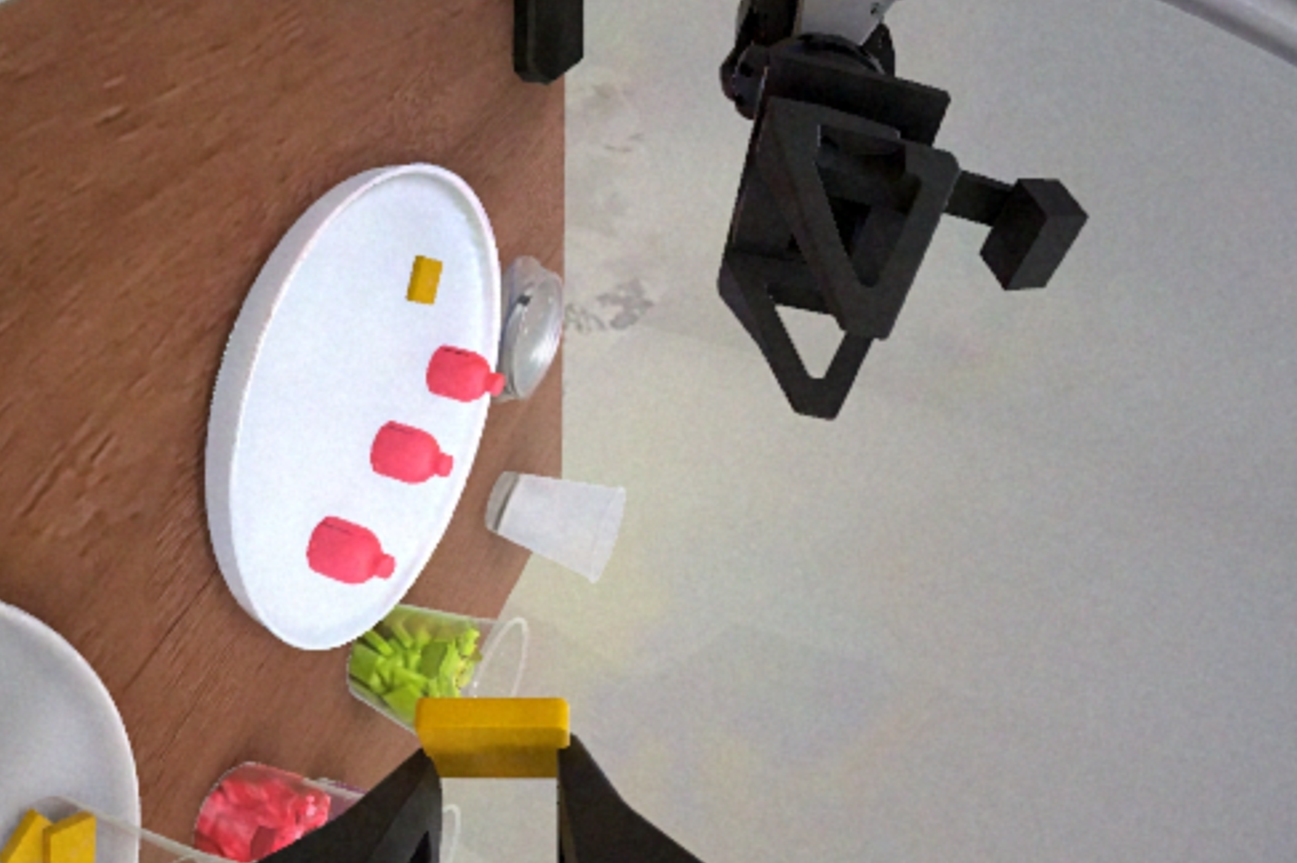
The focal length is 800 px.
Q: Would you say the white container located at (589,512) is wider than 4 in?
A) Yes B) No
A: B
Q: Who is nearer to the camera, the small pink bottle located at (334,544) or the white container located at (589,512)?
A) the white container B) the small pink bottle
A: B
